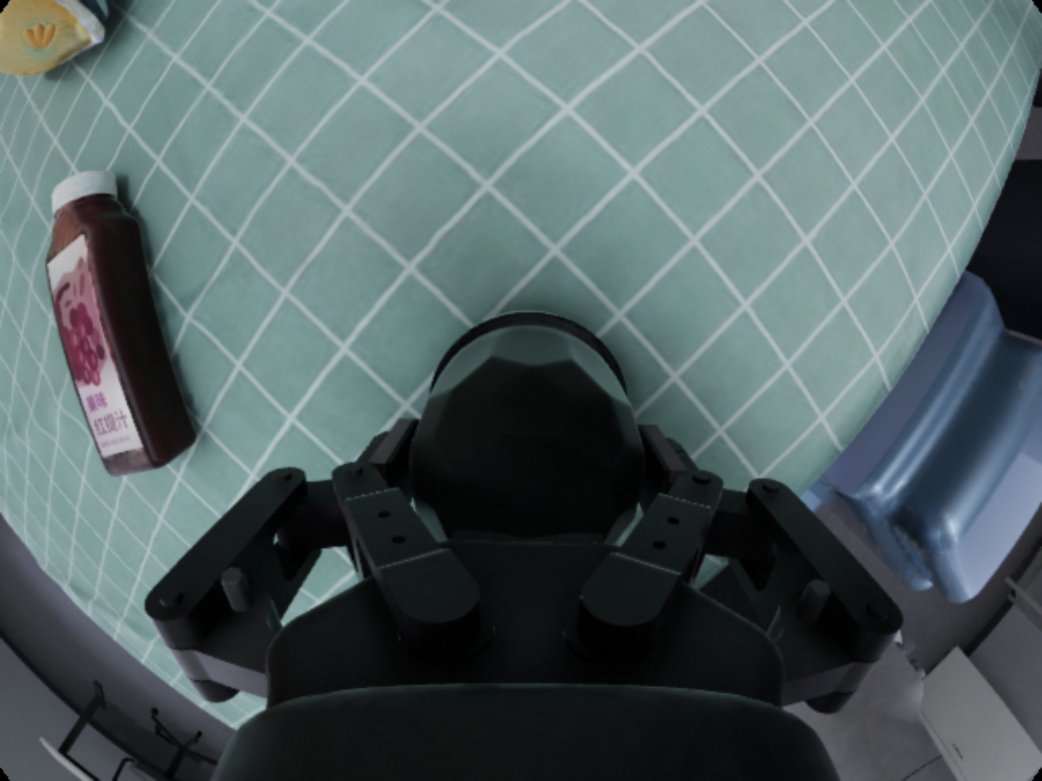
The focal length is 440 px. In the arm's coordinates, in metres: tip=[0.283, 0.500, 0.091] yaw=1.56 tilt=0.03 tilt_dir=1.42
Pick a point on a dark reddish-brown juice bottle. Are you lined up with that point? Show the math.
Dark reddish-brown juice bottle: at (129, 358)
Where the gripper would land: (524, 406)
Offset right in the picture ~ -0.189 m
Offset up in the picture ~ 0.029 m
Picture right, in the arm's axes = (cos(yaw), sin(yaw)) = (cos(1.56), sin(1.56)) = (0.011, 1.000)
Picture up, in the arm's axes = (-sin(yaw), cos(yaw)) = (-1.000, 0.011)
Move = offset right * picture right + offset up * picture up = -0.189 * (0.011, 1.000) + 0.029 * (-1.000, 0.011) = (-0.031, -0.189) m
Goal = tip + move = (0.283, 0.500) + (-0.031, -0.189) = (0.252, 0.311) m
Distance to move = sqrt((-0.031)**2 + (-0.189)**2) = 0.192 m
Lined up (within 0.02 m)? 0.192 >= 0.02, so no
